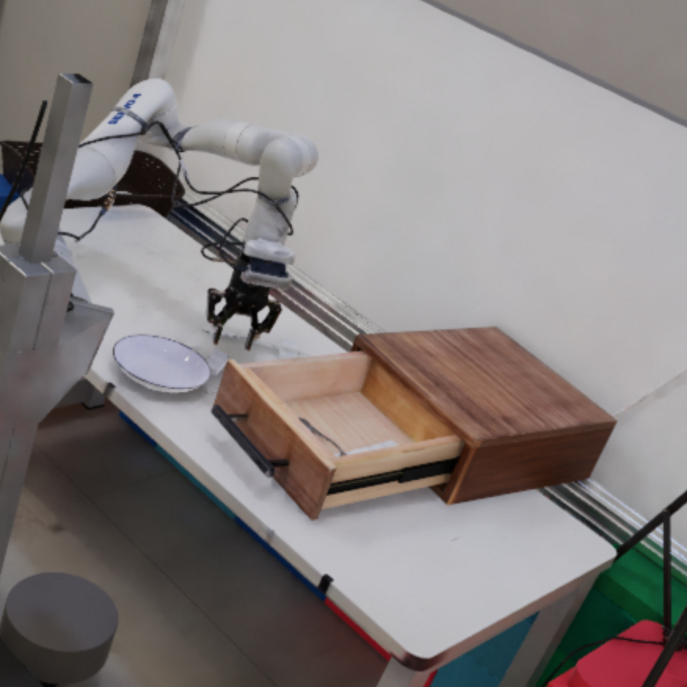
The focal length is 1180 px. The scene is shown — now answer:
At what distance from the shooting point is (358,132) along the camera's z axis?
8.827 feet

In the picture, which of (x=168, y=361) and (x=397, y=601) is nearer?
(x=397, y=601)

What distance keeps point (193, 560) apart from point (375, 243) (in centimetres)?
81.8

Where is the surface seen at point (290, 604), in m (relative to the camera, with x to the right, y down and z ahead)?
(-0.115, 0.568, 2.585)

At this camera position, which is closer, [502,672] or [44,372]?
[44,372]

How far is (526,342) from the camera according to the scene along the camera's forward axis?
8.109 ft

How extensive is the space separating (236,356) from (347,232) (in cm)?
56.4

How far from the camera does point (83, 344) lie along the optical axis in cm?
160.7

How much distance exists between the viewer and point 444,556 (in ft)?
6.392

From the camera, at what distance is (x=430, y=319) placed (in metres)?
2.625

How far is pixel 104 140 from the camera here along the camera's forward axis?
2012 mm

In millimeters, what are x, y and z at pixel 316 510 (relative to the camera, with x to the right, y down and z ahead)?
(-44, 266, 1891)

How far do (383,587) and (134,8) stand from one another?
198.9cm

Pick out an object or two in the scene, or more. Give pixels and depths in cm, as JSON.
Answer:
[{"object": "brown wooden box", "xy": [477, 388], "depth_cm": 221.0}]

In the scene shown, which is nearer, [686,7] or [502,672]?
[686,7]

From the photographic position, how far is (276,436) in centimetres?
195.4

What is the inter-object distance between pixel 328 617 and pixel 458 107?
3.713 feet

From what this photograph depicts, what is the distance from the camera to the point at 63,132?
1.366 meters
